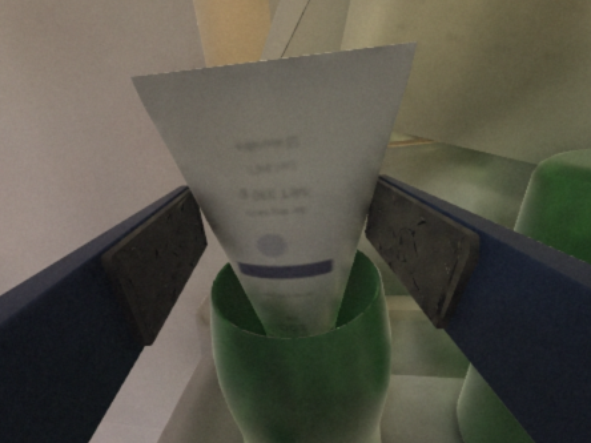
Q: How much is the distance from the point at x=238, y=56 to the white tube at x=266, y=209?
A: 13.1 cm
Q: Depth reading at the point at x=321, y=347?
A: 8.3 cm
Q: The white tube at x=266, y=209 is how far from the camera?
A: 8.3 cm
